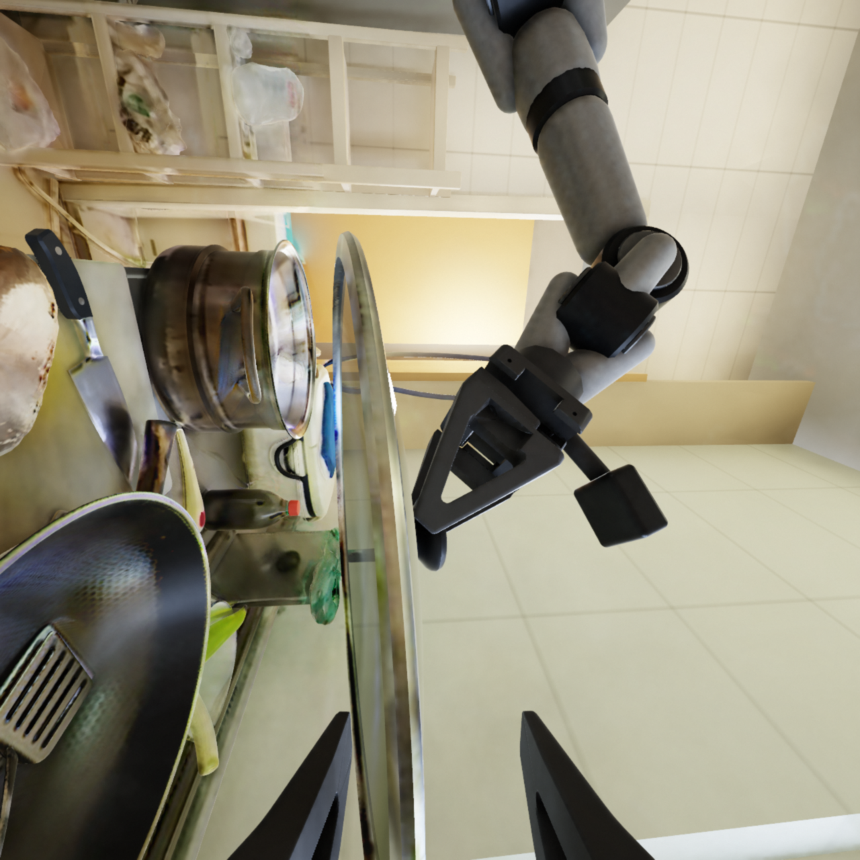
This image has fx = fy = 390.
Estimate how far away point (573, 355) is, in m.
0.273
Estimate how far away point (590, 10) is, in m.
0.317
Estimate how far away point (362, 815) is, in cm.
19.7
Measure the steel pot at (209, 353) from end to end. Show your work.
Real span ≈ 25.8 cm
Endpoints: (224, 247), (233, 433)
Span in pixels = √((233 - 224)² + (433 - 247)²) = 186 px
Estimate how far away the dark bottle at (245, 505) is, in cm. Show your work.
Real span ≈ 6.3 cm
Endpoints: (245, 489), (246, 529)
Span in pixels = √((246 - 245)² + (529 - 489)²) = 40 px
Distance = focal length × real span / span in pixels = 390 × 6.3 / 40 = 61.4 cm
